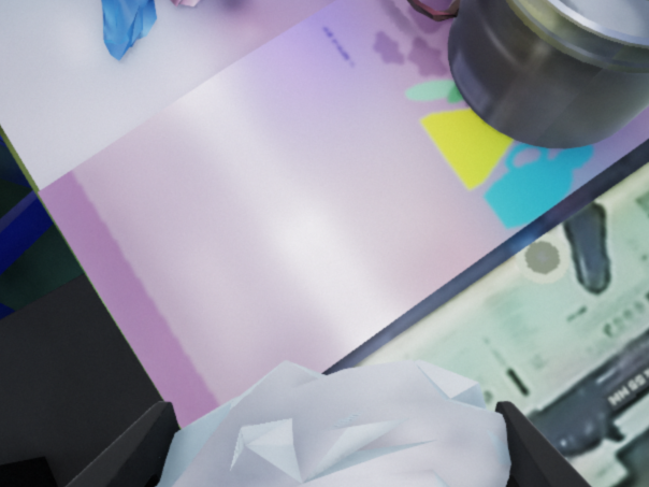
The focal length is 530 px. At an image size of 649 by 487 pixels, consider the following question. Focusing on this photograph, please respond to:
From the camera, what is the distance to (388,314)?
280mm

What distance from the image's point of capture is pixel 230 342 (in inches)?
11.11

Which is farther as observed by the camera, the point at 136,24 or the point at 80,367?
the point at 80,367

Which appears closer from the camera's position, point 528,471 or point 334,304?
point 528,471

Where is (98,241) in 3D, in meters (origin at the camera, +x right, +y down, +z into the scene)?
(-0.127, -0.001, 0.304)

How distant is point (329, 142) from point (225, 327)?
0.398 ft

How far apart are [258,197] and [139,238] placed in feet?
0.231

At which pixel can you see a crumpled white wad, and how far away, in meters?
[300, 430], 0.100 meters

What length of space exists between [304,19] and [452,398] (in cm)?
28.3

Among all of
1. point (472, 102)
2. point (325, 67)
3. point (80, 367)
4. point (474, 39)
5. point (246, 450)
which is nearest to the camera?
point (246, 450)

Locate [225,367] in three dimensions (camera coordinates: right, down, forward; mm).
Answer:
(-52, 65, 279)

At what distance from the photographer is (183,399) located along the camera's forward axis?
27.6cm

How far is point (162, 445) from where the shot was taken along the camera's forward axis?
113 millimetres

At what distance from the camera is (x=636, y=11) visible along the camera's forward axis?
0.293m

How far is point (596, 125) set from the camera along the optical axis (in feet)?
0.899

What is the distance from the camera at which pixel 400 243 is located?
291 mm

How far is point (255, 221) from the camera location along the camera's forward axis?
300 mm

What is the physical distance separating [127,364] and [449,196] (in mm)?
693
